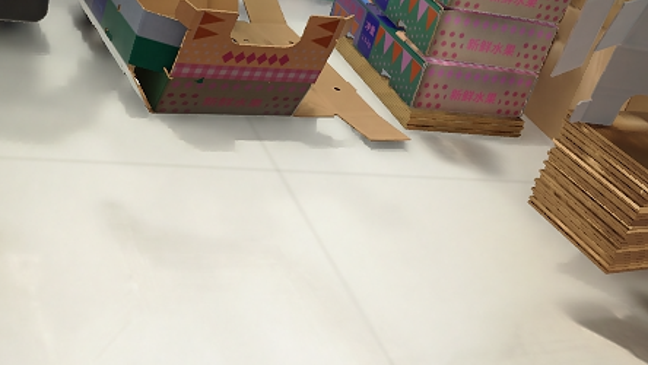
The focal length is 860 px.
### How far off is the fruit box near (496, 94) from whoever took this picture?
approx. 157 centimetres

### Is point (126, 29) more than 90 centimetres from where the picture was taken?
yep

### Compute the norm of the vector from the fruit box near (496, 94) to point (148, 88).
approx. 64 centimetres

### How far does point (463, 44) sit from point (238, 38)?
approx. 44 centimetres

